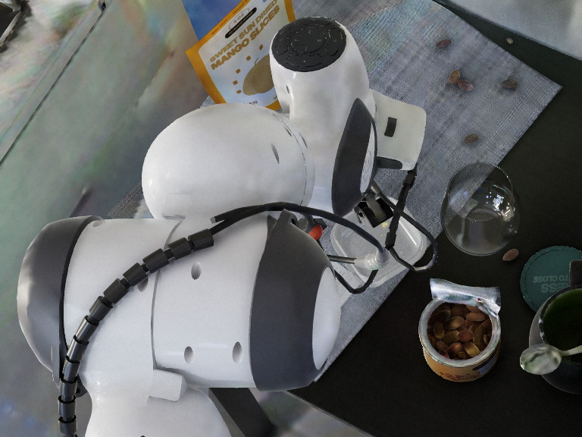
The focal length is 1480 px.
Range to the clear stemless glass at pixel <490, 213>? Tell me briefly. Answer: 1.65m.
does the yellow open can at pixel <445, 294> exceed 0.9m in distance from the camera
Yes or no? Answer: Yes
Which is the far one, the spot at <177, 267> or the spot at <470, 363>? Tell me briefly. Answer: The spot at <470, 363> is farther.
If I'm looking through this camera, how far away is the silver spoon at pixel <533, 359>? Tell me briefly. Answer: 1.44m or so.
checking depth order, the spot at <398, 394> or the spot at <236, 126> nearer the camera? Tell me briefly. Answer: That would be the spot at <236, 126>.
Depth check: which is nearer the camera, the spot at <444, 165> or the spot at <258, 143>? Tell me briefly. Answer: Going with the spot at <258, 143>.
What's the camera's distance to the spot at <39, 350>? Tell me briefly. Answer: It's about 0.99m away.
